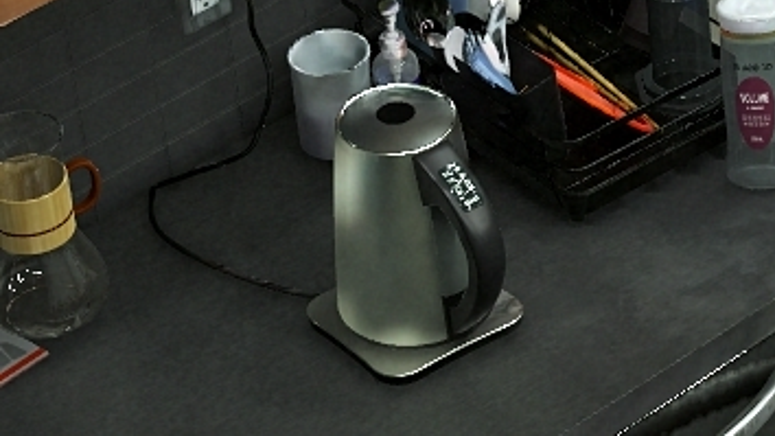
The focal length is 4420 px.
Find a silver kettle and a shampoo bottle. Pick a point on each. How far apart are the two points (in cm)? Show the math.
Silver kettle: at (417, 193), depth ≈ 418.7 cm
Shampoo bottle: at (756, 121), depth ≈ 442.9 cm
Offset in the image plane ≈ 33.8 cm
Depth offset = 442.9 - 418.7 = 24.2 cm
Distance = √(offset in the image plane² + depth offset²) = √(33.8² + 24.2²) = 41.6 cm
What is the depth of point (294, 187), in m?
4.543
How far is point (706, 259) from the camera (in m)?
4.387
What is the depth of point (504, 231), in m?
4.452
